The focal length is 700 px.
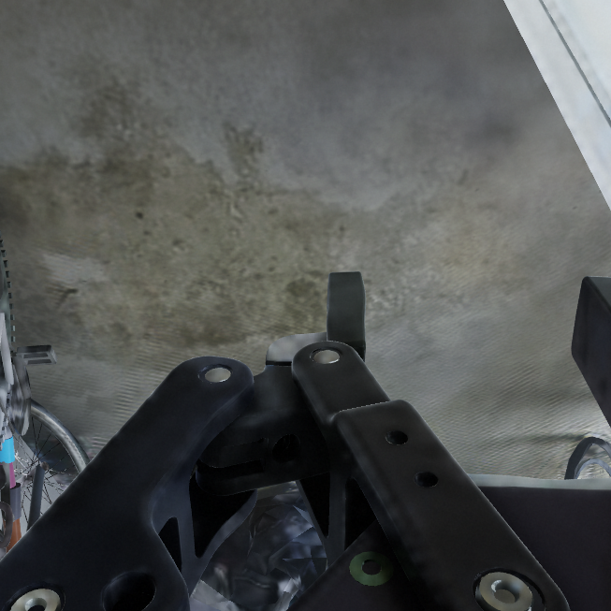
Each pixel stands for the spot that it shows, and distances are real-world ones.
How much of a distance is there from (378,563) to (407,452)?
0.014 metres

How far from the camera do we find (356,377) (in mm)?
116

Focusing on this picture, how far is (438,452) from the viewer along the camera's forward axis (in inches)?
3.62

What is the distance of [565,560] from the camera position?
8.5 centimetres

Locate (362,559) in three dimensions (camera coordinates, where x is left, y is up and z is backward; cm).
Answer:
(-0.7, -3.0, -8.6)

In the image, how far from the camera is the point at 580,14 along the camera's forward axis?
342 mm

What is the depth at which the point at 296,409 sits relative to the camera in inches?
4.67

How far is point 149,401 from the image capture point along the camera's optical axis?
11.1 centimetres

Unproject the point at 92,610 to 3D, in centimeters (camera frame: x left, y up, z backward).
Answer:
(2.2, -3.2, -7.7)

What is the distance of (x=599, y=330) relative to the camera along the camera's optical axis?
15.0 cm

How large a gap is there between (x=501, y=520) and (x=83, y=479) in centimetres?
5.3

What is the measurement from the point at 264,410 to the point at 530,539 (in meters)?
0.047

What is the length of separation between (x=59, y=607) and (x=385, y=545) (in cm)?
3.7

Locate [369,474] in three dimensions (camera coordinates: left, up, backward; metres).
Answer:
(-0.008, -0.021, -0.090)

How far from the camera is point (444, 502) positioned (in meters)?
0.084

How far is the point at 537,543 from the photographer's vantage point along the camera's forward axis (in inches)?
3.44
